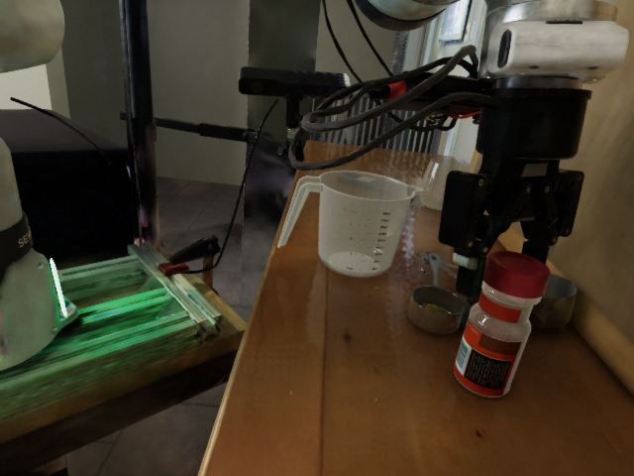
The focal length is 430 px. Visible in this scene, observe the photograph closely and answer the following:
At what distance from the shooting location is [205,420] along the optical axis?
142.8 centimetres

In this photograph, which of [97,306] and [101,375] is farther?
[97,306]

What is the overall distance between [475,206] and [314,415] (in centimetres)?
21.2

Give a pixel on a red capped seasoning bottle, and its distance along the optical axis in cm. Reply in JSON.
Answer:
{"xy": [484, 361], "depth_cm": 38.2}

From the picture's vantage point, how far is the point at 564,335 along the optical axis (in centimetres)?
50.7

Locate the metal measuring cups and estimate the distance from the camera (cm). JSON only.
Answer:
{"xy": [431, 318], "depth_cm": 47.5}

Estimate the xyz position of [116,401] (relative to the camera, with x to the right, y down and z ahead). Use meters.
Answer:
(-0.250, 0.203, 0.530)

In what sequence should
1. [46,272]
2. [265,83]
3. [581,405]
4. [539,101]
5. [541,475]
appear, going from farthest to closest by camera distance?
[265,83]
[46,272]
[581,405]
[541,475]
[539,101]

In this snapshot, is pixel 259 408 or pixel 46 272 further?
pixel 46 272

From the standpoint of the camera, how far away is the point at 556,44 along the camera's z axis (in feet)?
0.820

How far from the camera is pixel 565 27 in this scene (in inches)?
9.99

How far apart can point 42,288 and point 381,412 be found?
386mm

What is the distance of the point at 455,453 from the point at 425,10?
351mm

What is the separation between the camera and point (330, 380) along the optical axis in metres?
0.396

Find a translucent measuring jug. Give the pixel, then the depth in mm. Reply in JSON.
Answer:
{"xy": [355, 214], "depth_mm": 530}

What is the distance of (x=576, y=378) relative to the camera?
1.432 feet

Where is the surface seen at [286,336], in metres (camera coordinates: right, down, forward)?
(-0.032, 0.104, 0.450)

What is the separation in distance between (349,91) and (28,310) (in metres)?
0.401

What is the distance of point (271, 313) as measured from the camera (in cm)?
48.5

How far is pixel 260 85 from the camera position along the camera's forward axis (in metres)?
0.657
